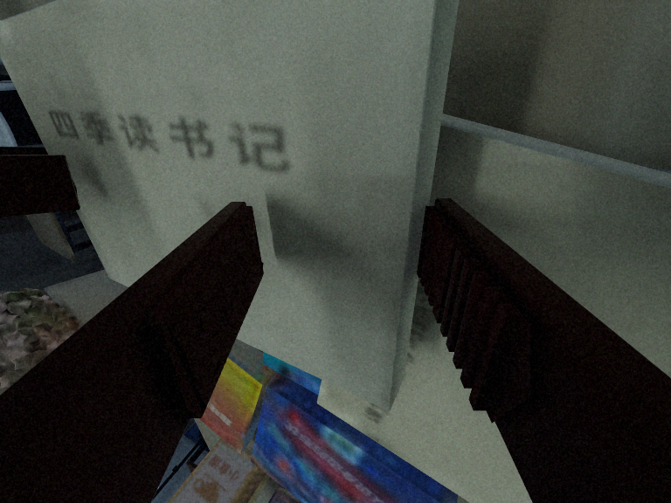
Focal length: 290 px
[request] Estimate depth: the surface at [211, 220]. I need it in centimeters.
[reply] 6.4 cm
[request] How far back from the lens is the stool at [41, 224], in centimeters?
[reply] 129.9 cm
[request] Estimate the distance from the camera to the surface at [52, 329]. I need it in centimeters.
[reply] 25.1 cm
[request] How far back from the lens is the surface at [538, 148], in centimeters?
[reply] 7.9 cm
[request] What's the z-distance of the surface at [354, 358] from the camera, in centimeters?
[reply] 9.6 cm
